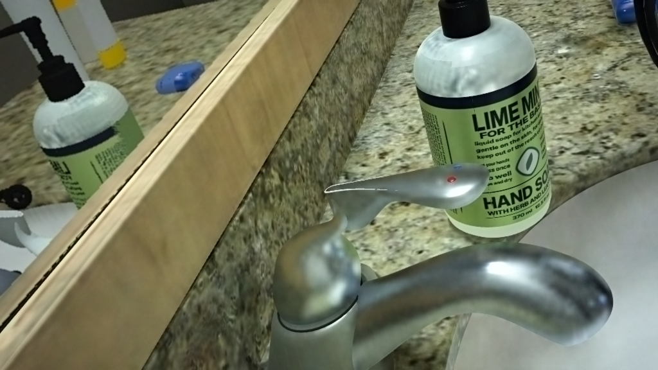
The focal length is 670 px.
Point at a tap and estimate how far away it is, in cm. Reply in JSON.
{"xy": [470, 275], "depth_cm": 27.9}
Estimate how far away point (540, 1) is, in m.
0.700
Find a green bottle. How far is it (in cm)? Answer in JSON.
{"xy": [493, 124], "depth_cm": 36.0}
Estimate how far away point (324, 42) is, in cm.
51.4
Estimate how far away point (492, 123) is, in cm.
35.9
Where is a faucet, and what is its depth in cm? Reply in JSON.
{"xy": [329, 275], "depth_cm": 30.1}
